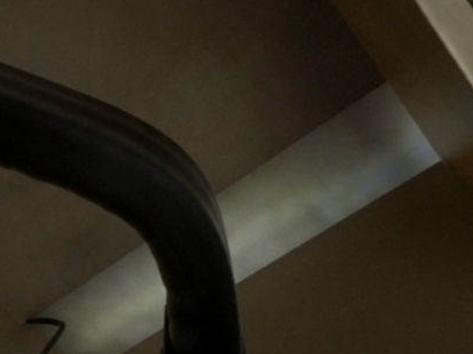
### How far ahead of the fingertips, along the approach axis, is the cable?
About 24.2 cm

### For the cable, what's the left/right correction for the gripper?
12.2 cm left

